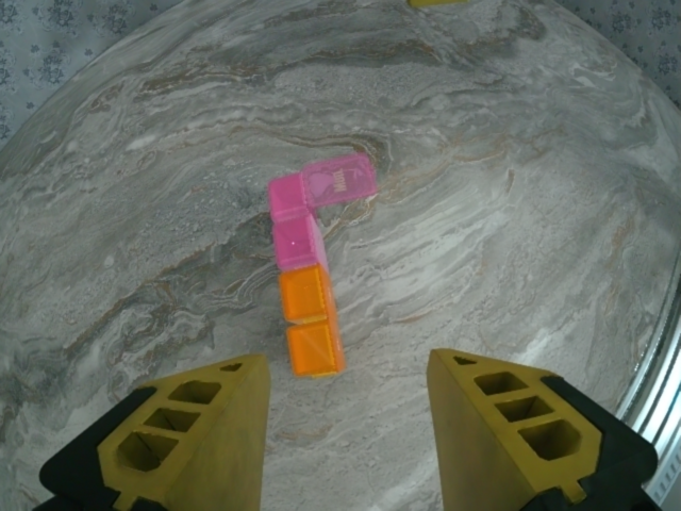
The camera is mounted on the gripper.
### Range to point (427, 198), in millimetres? Answer in JSON.
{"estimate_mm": 220}

### Which has the larger distance to the camera, point (253, 355) or point (132, 1)? Answer in JSON.
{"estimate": "point (132, 1)"}

### So how far away from us is point (294, 507) in this picture, in millimetres? Answer in JSON.
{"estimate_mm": 156}

### Say the depth of point (133, 409). I need it in millimetres. Answer in JSON.
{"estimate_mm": 53}

### Give the 3D distance separating point (294, 507) and point (132, 1). I need it in millimetres. Answer in JSON.
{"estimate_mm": 591}

### Point (368, 372) to point (253, 355), how far, in millimetres? Answer in JSON.
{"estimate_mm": 114}

### Report the depth value at point (431, 241). I need it in millimetres. Answer in JSON.
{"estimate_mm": 210}

